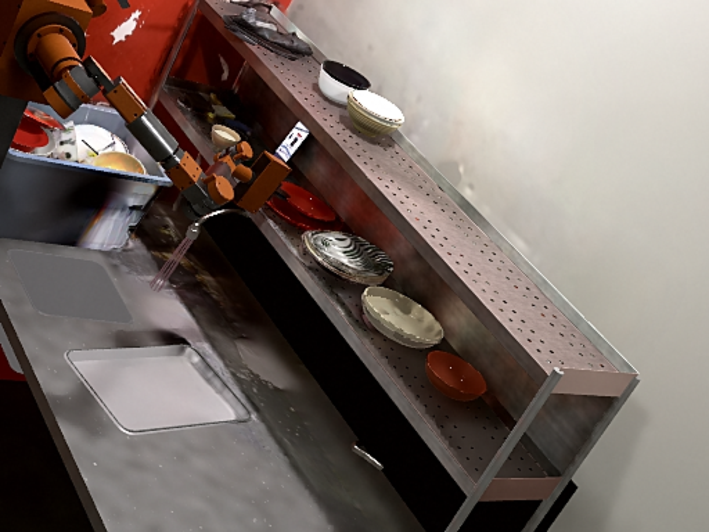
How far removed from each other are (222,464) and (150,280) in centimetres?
81.6

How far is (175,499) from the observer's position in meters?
2.99

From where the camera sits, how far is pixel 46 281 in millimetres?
3702

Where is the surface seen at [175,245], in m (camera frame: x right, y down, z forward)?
(-0.576, -0.064, 4.081)

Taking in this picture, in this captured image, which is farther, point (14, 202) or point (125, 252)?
point (125, 252)

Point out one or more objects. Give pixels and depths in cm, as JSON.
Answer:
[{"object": "red plate", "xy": [309, 204], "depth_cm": 361.1}, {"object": "red bowl", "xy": [464, 380], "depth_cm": 318.7}, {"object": "cream dish", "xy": [393, 315], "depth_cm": 331.0}, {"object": "cream dishes", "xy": [371, 316], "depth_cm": 318.7}, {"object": "black plastic bags", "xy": [243, 24], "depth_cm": 372.2}, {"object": "striped dish", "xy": [335, 247], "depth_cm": 342.4}]

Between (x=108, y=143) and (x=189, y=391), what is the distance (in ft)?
2.98

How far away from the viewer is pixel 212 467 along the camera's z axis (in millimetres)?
3167

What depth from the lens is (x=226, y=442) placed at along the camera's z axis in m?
3.29

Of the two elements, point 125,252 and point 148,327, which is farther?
point 125,252

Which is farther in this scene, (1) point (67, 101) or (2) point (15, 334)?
(2) point (15, 334)

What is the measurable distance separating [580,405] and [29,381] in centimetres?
135.0

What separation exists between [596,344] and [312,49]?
141.0 cm

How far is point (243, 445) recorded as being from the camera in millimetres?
3314

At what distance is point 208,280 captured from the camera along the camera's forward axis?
13.094 ft

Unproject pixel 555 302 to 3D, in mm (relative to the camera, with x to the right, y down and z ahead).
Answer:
(483, 88, 3046)

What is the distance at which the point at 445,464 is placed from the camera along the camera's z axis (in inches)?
113.68

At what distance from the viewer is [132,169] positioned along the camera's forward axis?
12.576 ft
